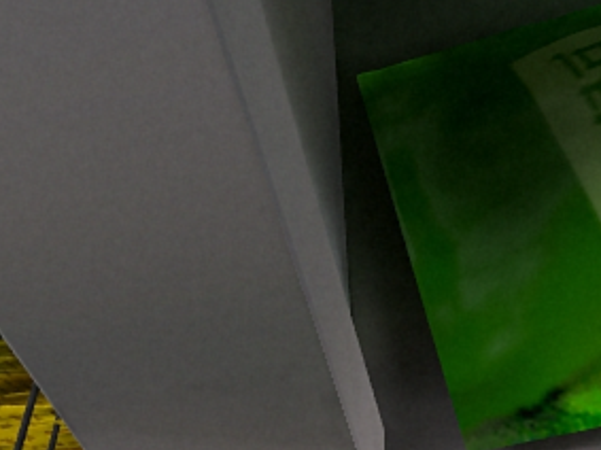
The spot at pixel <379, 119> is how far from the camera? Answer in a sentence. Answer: The picture puts the spot at pixel <379, 119> at a depth of 0.341 meters.
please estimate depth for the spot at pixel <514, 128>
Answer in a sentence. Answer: The camera is separated from the spot at pixel <514, 128> by 0.302 meters.
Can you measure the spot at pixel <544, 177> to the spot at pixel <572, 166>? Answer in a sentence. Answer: The real-world distance between the spot at pixel <544, 177> and the spot at pixel <572, 166> is approximately 0.009 meters.
